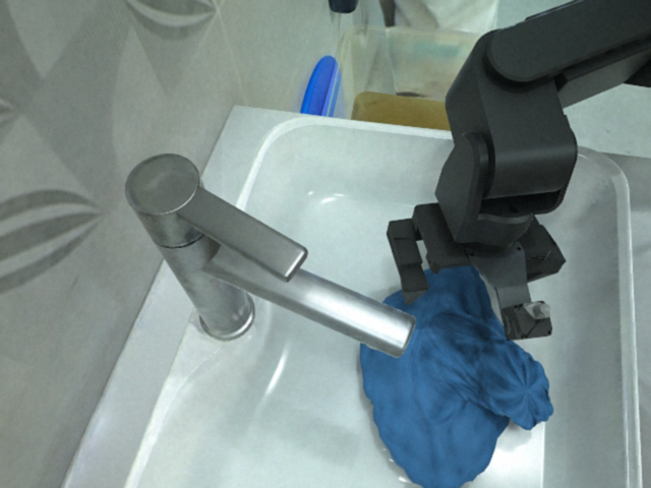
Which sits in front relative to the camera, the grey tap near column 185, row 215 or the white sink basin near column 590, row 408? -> grey tap
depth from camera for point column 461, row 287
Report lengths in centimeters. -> 52.4
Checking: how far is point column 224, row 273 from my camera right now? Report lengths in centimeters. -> 33.0
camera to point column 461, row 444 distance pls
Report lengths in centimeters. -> 44.5
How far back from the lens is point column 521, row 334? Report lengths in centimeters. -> 36.8
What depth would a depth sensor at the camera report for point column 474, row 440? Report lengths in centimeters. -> 44.8
